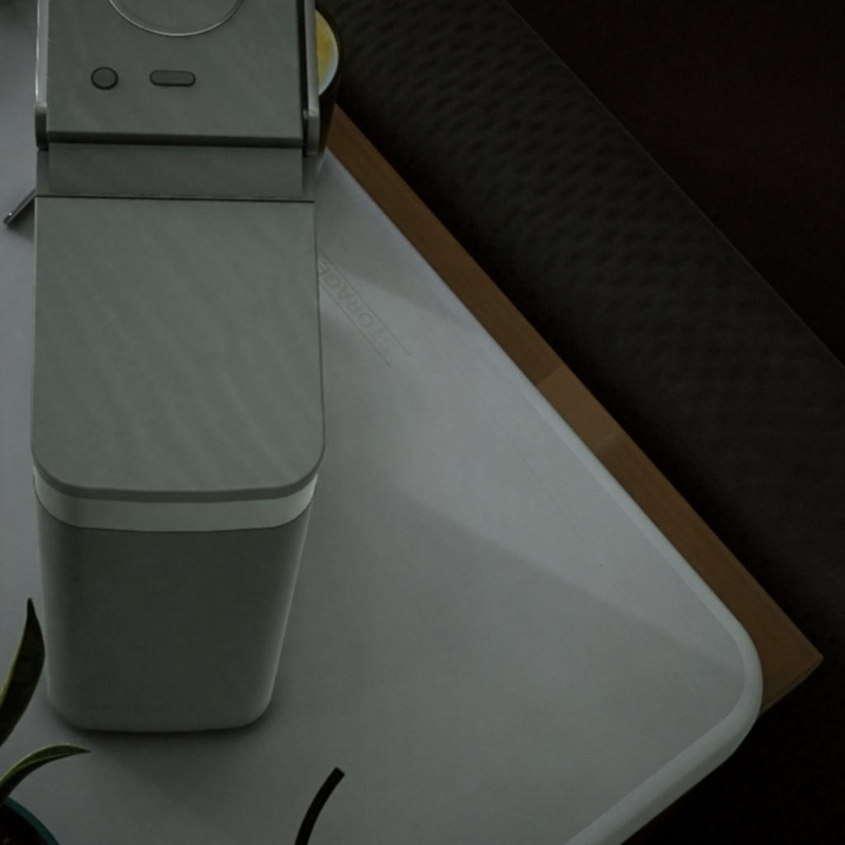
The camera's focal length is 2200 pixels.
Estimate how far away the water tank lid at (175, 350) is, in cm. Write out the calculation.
Real size ≈ 11.0 cm
Endpoints: (32, 348), (321, 354)
Size in the image = √((321 - 32)² + (354 - 348)²) = 289 px
Distance from the camera = focal length × real size / size in the image = 2200 × 11.0 / 289 = 83.7 cm
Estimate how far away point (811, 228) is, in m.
1.55
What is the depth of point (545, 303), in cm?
131.4
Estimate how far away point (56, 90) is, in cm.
87.2
